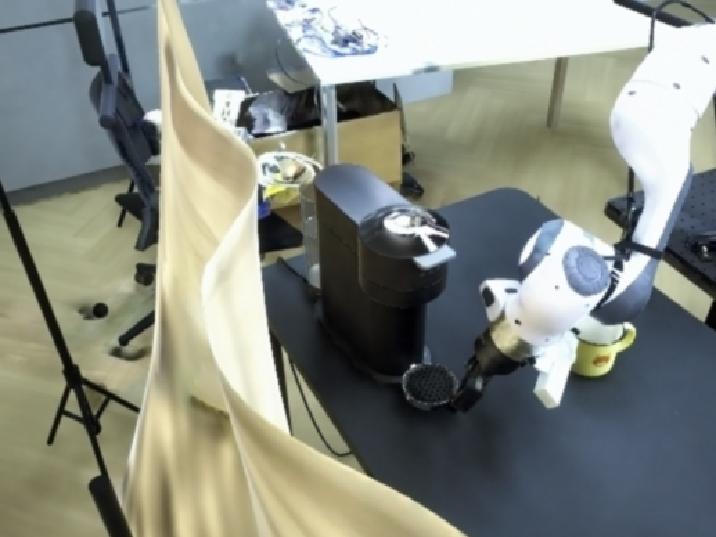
<question>Nearer to camera: the surface at (694, 209), or the black coffee machine seen at (398, 237)?</question>
<answer>The black coffee machine seen at (398, 237)</answer>
<question>how far away is the round drip tray seen at (420, 390) from the camera in this shot
I need it in centimetres. No need to be exact. Spell it out.</question>
<answer>One hundred seventeen centimetres</answer>
<question>Which is nearer to the camera, would you say: the surface at (369, 159) or the surface at (686, 392)?</question>
<answer>The surface at (686, 392)</answer>
<question>Please tell me whether the surface at (381, 58) or the surface at (453, 480) is farther from the camera.</question>
<answer>The surface at (381, 58)</answer>
